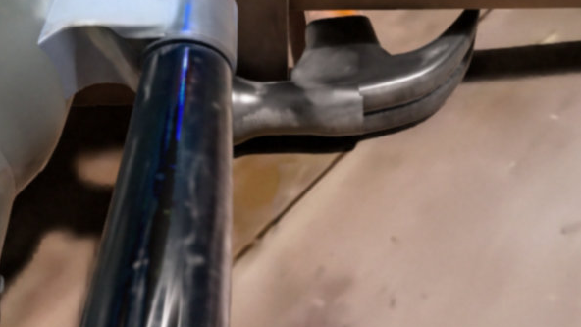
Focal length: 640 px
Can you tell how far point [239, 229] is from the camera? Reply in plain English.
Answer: Its depth is about 9.1 inches.
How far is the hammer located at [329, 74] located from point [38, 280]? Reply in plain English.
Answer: About 5.1 inches apart.
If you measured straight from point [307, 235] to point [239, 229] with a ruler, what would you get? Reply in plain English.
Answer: It's about 1.0 inches.
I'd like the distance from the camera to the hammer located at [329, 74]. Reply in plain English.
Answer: The depth is 9.5 inches.
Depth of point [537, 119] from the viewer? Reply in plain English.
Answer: Roughly 9.9 inches.
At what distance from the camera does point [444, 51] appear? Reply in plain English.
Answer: 9.6 inches from the camera.
